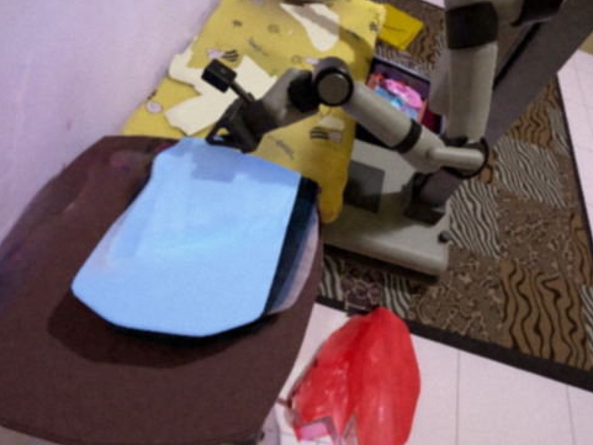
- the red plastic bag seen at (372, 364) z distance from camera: 1.11 m
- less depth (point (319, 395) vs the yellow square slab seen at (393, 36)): Point (319, 395)
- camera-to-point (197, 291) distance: 0.60 m
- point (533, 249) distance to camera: 1.51 m
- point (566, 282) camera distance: 1.44 m
